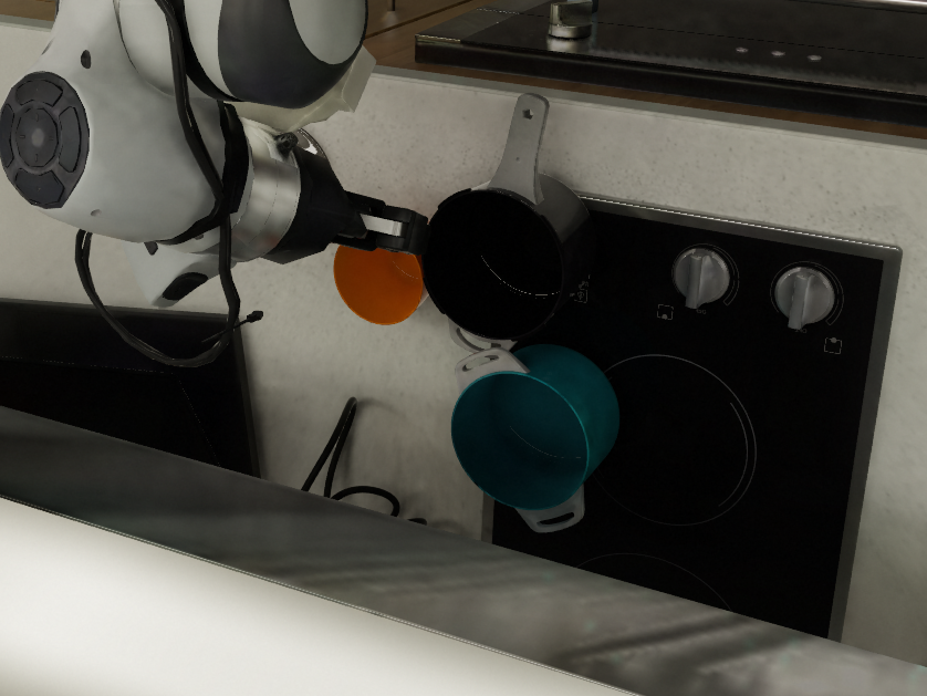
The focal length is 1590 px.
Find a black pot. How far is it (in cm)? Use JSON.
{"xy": [511, 238], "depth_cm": 122.9}
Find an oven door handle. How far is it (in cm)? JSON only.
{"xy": [824, 1], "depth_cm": 134.8}
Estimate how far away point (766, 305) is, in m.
1.149
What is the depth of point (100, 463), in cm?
71.2
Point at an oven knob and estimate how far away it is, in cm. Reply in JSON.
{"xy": [572, 26], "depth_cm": 135.0}
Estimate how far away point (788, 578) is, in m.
1.215
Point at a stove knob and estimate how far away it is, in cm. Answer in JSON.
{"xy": [805, 299], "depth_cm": 111.5}
